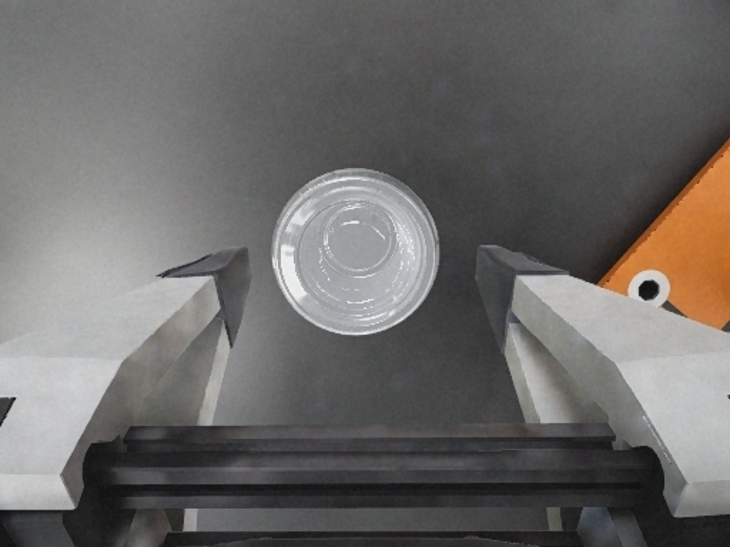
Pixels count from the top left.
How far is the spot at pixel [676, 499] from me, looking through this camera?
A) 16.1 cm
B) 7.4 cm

B) 7.4 cm

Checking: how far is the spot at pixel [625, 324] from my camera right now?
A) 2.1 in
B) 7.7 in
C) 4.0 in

C) 4.0 in

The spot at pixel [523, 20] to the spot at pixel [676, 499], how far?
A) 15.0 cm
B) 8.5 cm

A) 15.0 cm

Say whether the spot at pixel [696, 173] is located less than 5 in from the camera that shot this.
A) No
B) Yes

A) No

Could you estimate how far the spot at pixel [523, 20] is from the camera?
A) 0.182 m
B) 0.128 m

A) 0.182 m

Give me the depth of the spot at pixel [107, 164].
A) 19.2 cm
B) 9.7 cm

A) 19.2 cm

